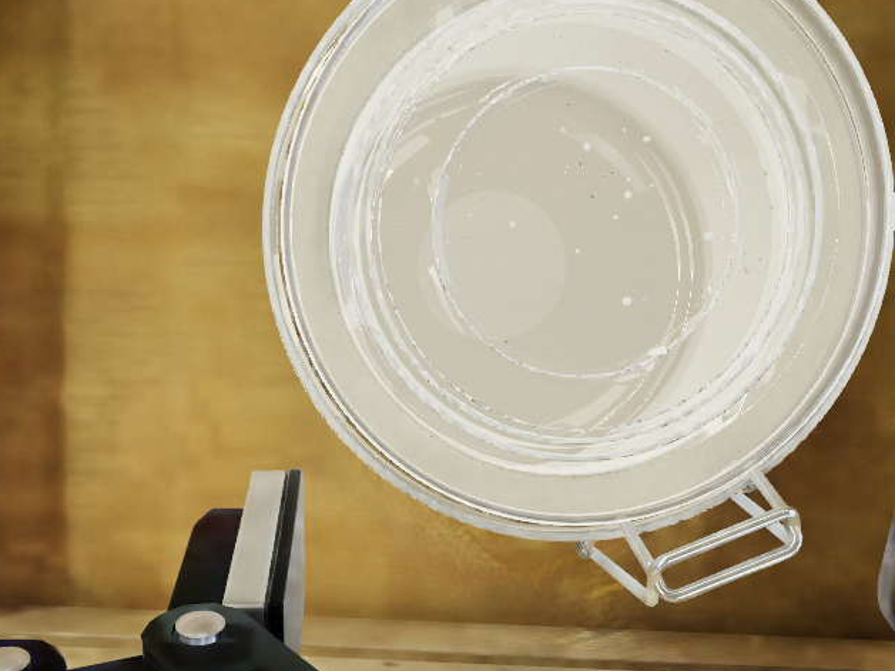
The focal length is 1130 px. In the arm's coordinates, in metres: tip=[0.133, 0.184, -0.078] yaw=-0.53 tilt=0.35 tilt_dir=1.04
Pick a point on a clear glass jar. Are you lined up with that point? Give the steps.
Clear glass jar: pixel (510, 170)
Spot straight below the gripper: (567, 489)
Error right in the image ~ -0.011 m
Error up in the image ~ 0.047 m
Image right, in the arm's axes = (cos(yaw), sin(yaw)) = (cos(-0.53), sin(-0.53)) = (0.863, -0.506)
Image up, in the arm's axes = (-sin(yaw), cos(yaw)) = (0.506, 0.863)
Move = error right * image right + error up * image up = -0.011 * (0.863, -0.506) + 0.047 * (0.506, 0.863) = (0.014, 0.046) m
Goal = tip + move = (0.133, 0.184) + (0.014, 0.046) = (0.147, 0.230) m
Distance to move = sqrt(0.014**2 + 0.046**2) = 0.048 m
Lined up (within 0.02 m)? 0.048 >= 0.02, so no
